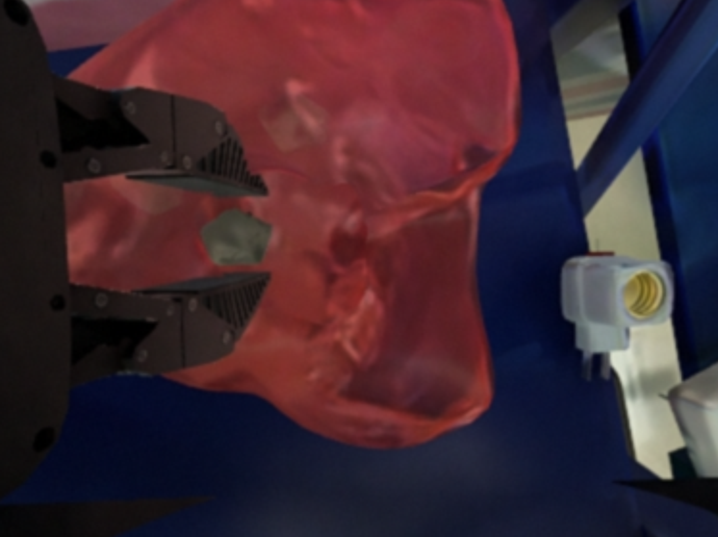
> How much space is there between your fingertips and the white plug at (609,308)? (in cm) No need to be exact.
20 centimeters
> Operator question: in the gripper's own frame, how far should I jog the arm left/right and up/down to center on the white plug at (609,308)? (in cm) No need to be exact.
19 centimeters to the right, 4 centimeters down
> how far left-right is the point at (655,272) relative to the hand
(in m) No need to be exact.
0.22 meters to the right
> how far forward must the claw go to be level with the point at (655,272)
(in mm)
12 millimeters
